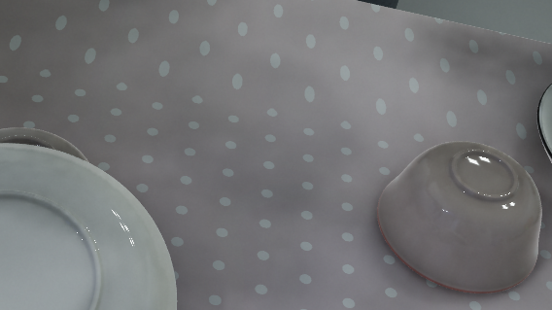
Query: How wide is the pinkish-grey bowl at [442, 193] where the fingers would close on it?
A) 58mm B) 118mm
Result: B) 118mm
